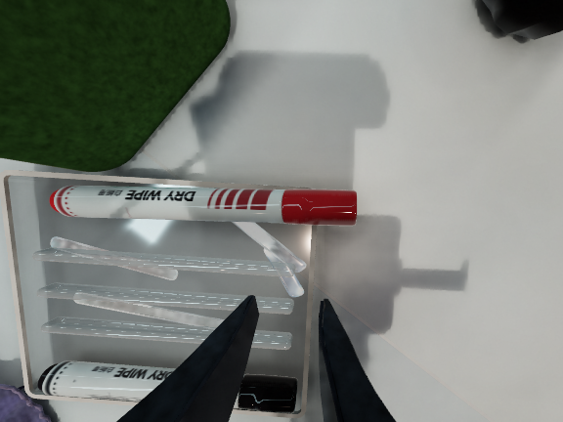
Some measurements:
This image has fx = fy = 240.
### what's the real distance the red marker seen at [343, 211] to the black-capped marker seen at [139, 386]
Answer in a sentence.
The red marker seen at [343, 211] and the black-capped marker seen at [139, 386] sit about 5.5 inches from each other.

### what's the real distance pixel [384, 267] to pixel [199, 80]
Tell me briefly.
Pixel [384, 267] and pixel [199, 80] sit about 5.3 inches from each other.

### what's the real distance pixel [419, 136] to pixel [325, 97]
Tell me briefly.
Pixel [419, 136] and pixel [325, 97] sit about 2.0 inches from each other.

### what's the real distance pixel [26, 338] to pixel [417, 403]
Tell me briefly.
Pixel [26, 338] and pixel [417, 403] sit about 8.5 inches from each other.

